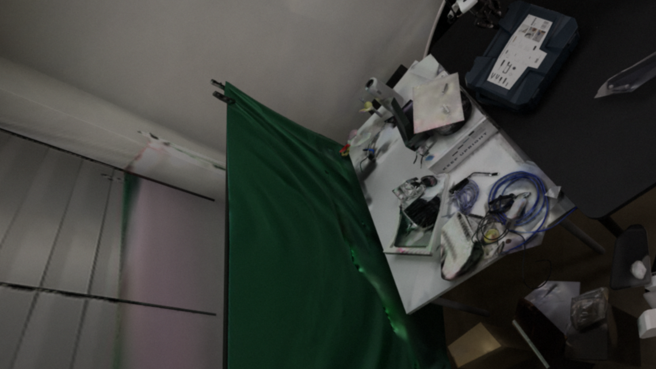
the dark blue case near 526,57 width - 0.28 m
